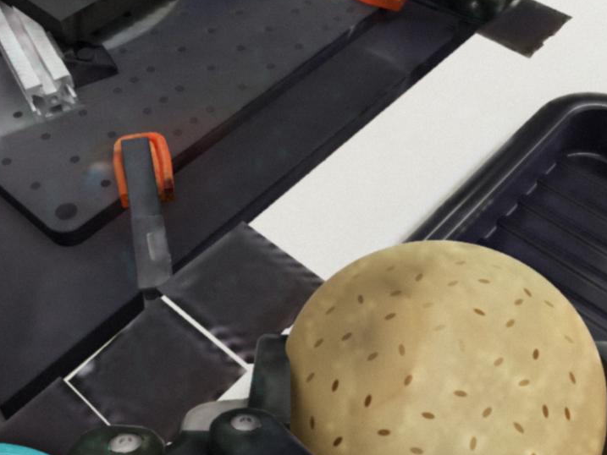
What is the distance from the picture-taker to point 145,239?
1.085 ft

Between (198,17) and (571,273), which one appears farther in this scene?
(198,17)

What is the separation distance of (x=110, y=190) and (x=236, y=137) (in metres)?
0.082

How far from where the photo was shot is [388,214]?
0.338m

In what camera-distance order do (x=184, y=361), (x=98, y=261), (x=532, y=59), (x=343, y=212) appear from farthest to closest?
(x=532, y=59)
(x=98, y=261)
(x=343, y=212)
(x=184, y=361)

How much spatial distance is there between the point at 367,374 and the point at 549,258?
8.23 inches

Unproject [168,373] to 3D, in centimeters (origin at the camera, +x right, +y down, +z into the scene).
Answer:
(-5.2, 5.7, 28.7)

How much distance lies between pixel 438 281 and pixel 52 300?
0.259 m

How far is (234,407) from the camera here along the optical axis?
134 mm

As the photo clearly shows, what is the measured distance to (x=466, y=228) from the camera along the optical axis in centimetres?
30.0

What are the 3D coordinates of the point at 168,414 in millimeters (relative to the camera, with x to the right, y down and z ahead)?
(-50, 70, 276)

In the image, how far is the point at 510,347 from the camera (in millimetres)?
137

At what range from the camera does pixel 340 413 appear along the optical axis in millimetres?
135

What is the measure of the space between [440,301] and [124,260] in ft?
0.845

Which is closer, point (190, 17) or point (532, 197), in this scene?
point (532, 197)

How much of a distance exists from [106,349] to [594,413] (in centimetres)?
20.5

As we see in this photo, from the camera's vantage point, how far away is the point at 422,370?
13.4cm

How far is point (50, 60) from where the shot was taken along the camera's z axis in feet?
1.339

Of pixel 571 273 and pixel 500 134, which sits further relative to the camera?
pixel 500 134

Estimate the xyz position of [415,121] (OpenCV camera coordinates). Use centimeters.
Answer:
(5.7, -5.4, 37.6)

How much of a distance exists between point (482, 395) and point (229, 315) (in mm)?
182

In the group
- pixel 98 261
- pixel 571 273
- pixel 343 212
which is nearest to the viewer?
pixel 571 273

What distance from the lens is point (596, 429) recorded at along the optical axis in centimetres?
13.6
